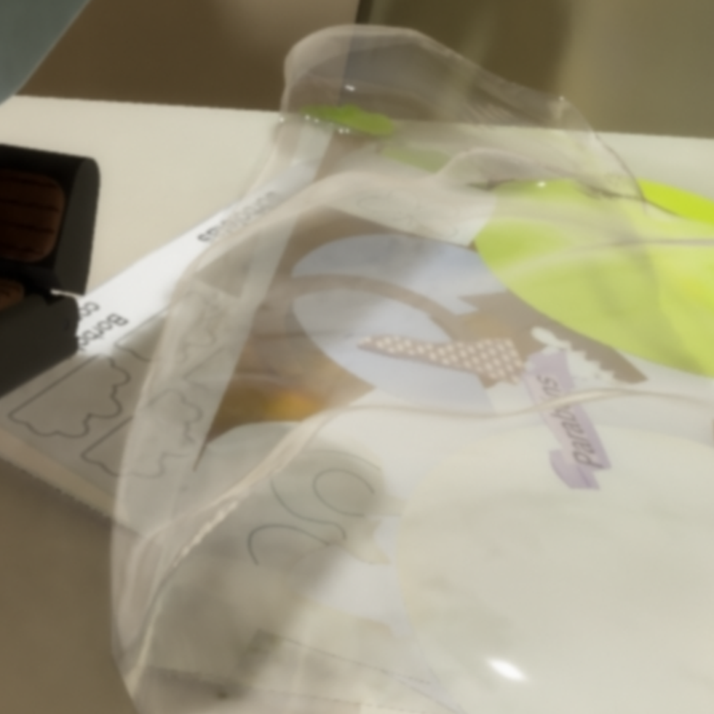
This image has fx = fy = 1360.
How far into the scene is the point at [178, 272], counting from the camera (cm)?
approximately 41.5 centimeters
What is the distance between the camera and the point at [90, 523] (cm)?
approximately 31.5 centimeters
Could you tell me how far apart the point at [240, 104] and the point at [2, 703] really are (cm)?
approximately 120.0 centimeters
